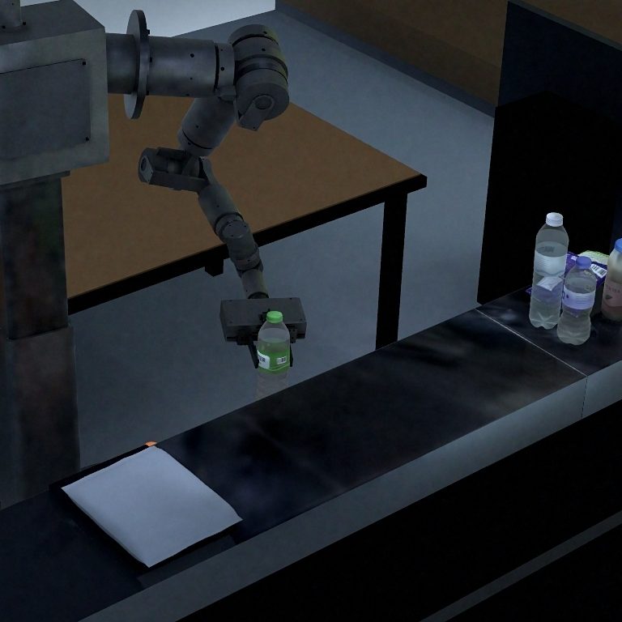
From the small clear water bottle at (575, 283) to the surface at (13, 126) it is 1.12 metres.
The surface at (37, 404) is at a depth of 3.58 metres.
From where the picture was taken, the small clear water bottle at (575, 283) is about 3.22 metres away.
